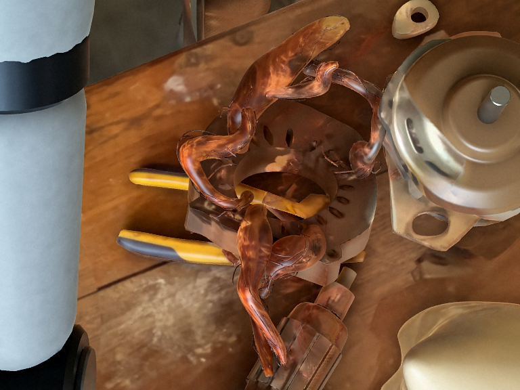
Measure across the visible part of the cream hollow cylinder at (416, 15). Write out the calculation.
Actual size ≈ 3.3 cm
Endpoints: (392, 27), (435, 8)
Size in the image = √((435 − 392)² + (27 − 8)²) = 47 px
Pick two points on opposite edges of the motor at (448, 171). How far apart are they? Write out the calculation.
Actual size ≈ 13.6 cm
Endpoints: (448, 38), (448, 248)
Size in the image = 248 − 38 = 210 px
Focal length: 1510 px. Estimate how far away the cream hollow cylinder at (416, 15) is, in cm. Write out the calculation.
Depth = focal length × actual size ÷ size in the image = 1510 × 3.3 ÷ 47 = 106.0 cm
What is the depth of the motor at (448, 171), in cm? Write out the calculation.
Depth = focal length × actual size ÷ size in the image = 1510 × 13.6 ÷ 210 = 97.8 cm
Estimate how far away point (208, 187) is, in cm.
92.9
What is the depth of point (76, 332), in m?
0.639
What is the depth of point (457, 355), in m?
0.907
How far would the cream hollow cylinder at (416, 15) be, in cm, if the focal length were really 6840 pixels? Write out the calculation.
Depth = focal length × actual size ÷ size in the image = 6840 × 3.3 ÷ 47 = 480.3 cm
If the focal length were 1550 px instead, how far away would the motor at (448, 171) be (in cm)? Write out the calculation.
Depth = focal length × actual size ÷ size in the image = 1550 × 13.6 ÷ 210 = 100.4 cm
